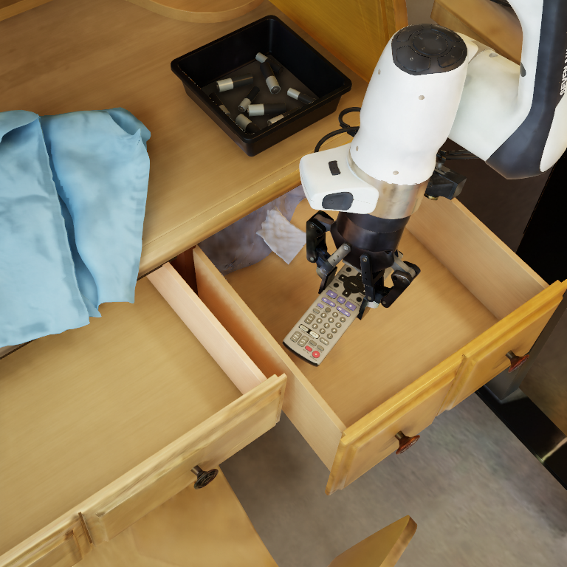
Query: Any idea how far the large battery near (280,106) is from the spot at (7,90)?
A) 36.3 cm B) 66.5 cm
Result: A)
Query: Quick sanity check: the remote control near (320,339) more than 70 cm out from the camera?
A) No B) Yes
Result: B)
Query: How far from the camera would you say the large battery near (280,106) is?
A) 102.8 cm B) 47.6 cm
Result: A)
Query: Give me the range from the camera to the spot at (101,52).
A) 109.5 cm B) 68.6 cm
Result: A)
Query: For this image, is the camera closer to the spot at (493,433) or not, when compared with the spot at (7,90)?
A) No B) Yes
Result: A)
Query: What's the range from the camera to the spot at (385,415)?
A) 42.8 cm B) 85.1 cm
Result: B)
